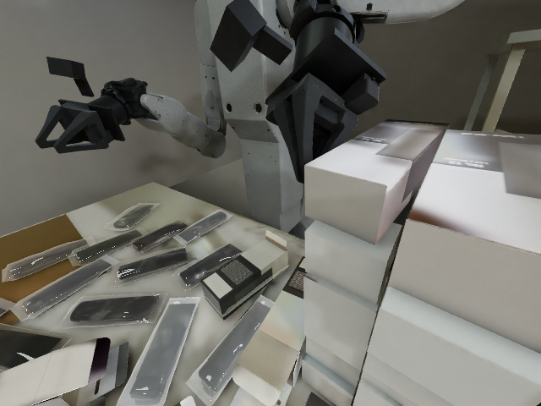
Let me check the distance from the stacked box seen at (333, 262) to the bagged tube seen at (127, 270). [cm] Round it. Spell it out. Forty-six centimetres
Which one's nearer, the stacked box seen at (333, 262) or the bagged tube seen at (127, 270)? The stacked box
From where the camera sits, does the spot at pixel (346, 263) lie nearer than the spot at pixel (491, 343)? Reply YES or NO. NO
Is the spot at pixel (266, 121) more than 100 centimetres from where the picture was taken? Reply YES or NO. NO
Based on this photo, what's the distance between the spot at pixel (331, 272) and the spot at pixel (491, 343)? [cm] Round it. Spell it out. Ten centimetres
